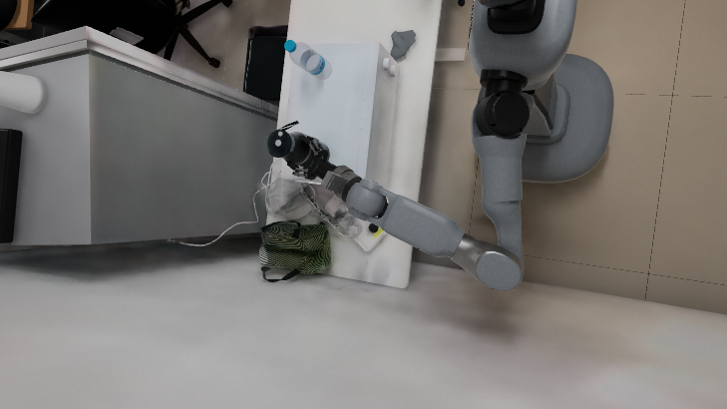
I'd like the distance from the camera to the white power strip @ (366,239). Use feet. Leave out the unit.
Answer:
5.3
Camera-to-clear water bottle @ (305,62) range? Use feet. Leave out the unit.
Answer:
4.2
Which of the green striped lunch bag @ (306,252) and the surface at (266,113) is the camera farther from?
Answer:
surface at (266,113)
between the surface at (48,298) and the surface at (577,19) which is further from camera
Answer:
surface at (577,19)
